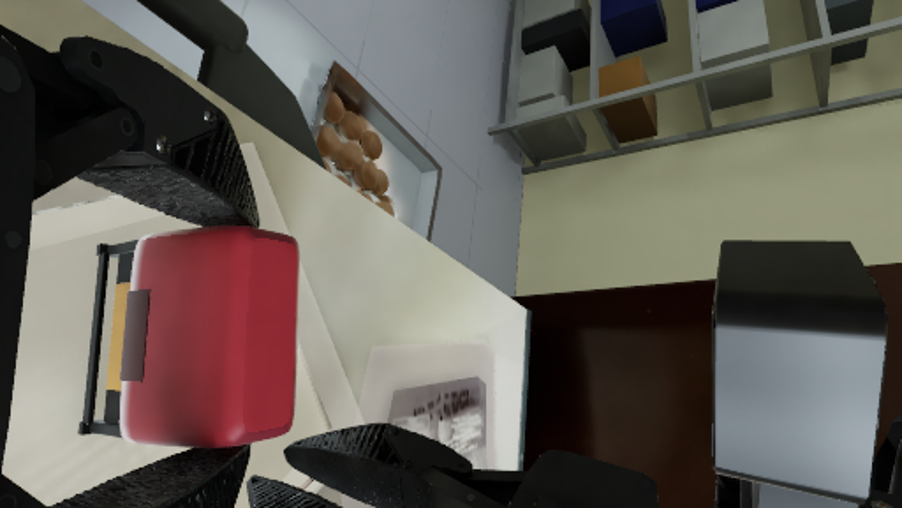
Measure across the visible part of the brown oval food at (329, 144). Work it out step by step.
Real span ≈ 10.0 cm
Edges: (320, 125), (336, 157)
Apparent span = √((336 - 320)² + (157 - 125)²) = 36 px
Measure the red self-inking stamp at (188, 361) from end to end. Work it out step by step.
Real span ≈ 6.7 cm
Edges: (185, 447), (195, 227)
Apparent span = √((195 - 185)² + (447 - 227)²) = 220 px
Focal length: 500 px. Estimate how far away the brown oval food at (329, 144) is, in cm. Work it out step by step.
Depth = focal length × real span / apparent span = 500 × 10.0 / 36 = 138.9 cm
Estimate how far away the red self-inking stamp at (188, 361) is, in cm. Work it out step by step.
Depth = focal length × real span / apparent span = 500 × 6.7 / 220 = 15.2 cm
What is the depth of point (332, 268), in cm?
30.9
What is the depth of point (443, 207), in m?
2.063
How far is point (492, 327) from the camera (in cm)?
47.5
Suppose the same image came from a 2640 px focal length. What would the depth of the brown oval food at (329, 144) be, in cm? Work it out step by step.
Depth = focal length × real span / apparent span = 2640 × 10.0 / 36 = 733.3 cm
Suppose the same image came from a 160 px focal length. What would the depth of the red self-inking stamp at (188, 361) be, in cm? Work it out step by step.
Depth = focal length × real span / apparent span = 160 × 6.7 / 220 = 4.9 cm
